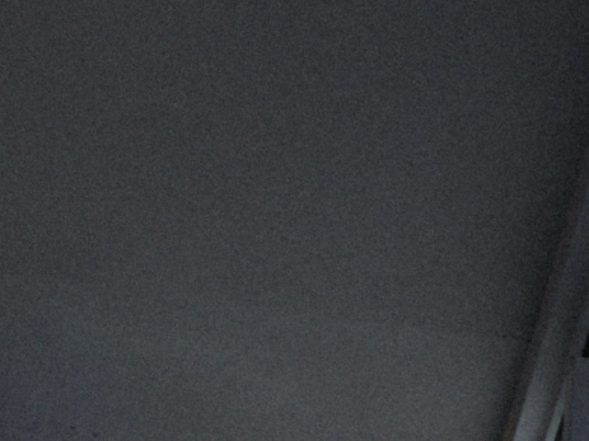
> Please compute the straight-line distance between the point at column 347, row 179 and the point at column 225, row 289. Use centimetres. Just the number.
29
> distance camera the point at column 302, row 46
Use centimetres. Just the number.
297
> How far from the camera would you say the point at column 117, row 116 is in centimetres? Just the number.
311
